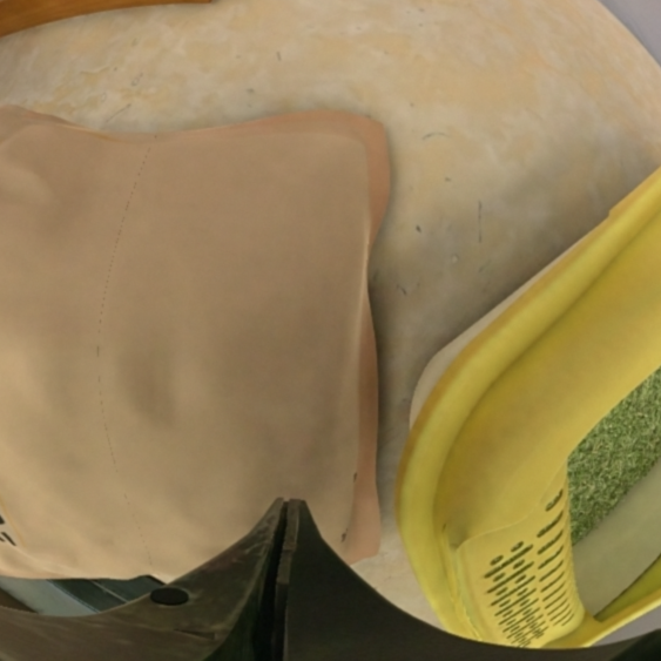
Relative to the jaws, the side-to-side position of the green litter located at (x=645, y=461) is 313 mm right.
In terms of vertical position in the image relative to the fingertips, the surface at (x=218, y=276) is further up.
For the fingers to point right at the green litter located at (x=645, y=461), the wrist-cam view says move down.
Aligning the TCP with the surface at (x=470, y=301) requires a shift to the right.
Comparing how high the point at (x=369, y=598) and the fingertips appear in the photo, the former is lower.
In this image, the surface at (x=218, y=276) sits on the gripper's left.
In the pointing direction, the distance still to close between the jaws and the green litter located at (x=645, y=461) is 30 mm.
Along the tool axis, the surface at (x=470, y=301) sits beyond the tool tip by 95 mm.
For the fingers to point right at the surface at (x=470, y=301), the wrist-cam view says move up.
